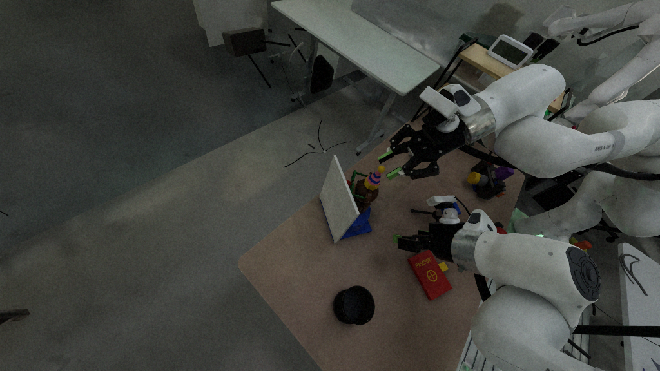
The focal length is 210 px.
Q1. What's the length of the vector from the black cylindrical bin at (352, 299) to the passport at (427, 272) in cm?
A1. It's about 25.3 cm.

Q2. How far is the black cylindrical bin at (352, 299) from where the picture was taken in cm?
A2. The depth is 57.0 cm.

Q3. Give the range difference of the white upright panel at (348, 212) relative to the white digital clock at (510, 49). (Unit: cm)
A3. About -28.5 cm.

